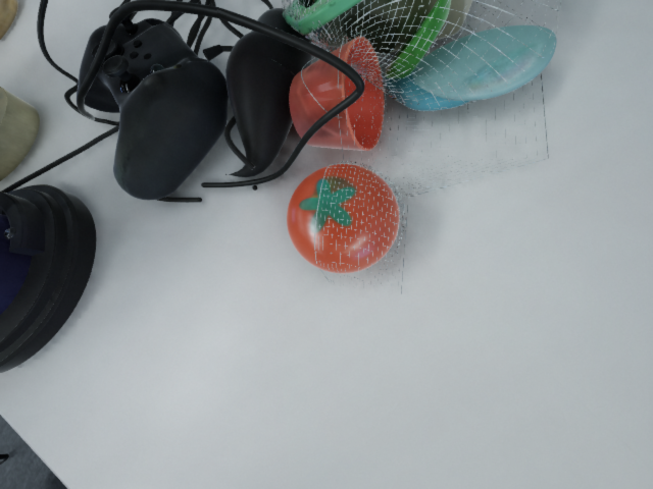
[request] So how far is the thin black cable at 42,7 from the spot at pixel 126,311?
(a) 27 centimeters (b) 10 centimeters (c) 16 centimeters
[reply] (a) 27 centimeters
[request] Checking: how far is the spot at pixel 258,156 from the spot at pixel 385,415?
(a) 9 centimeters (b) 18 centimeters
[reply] (b) 18 centimeters
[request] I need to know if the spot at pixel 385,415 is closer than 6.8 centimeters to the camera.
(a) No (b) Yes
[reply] (a) No
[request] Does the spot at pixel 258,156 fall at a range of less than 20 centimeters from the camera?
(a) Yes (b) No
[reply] (a) Yes
